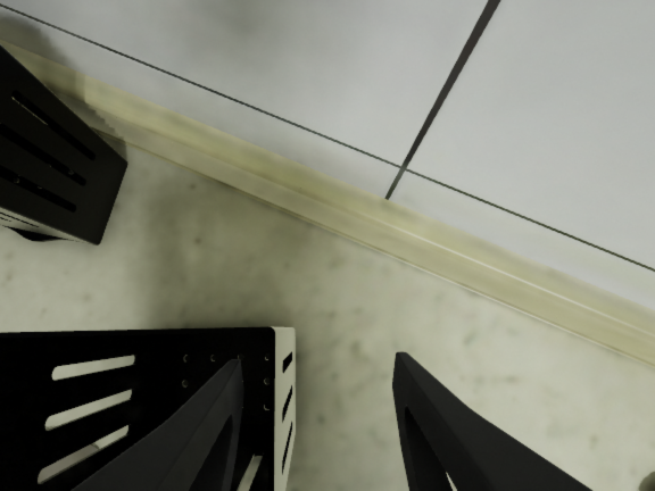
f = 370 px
camera-to-pixel (13, 282) distance: 23 cm
camera depth of pixel (117, 16): 14 cm
farther of pixel (607, 113) and pixel (271, 154): pixel (271, 154)
pixel (130, 277) depth value: 24 cm
distance camera to pixel (117, 235): 24 cm
